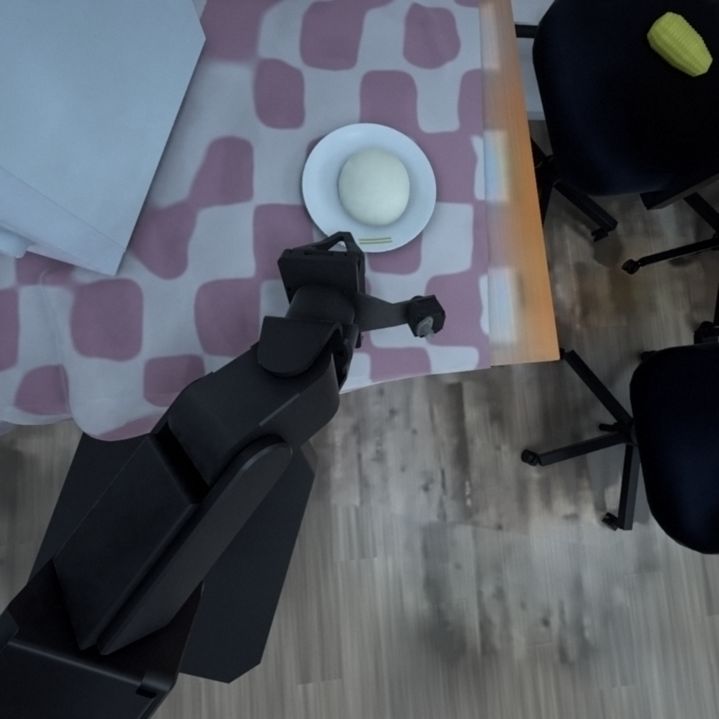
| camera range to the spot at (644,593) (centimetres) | 115.2 |
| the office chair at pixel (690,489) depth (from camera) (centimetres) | 72.6 |
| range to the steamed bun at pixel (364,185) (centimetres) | 34.5 |
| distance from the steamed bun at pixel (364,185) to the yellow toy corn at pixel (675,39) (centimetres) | 91.0 |
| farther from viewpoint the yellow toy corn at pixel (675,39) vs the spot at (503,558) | spot at (503,558) |
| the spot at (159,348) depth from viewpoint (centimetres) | 35.1 |
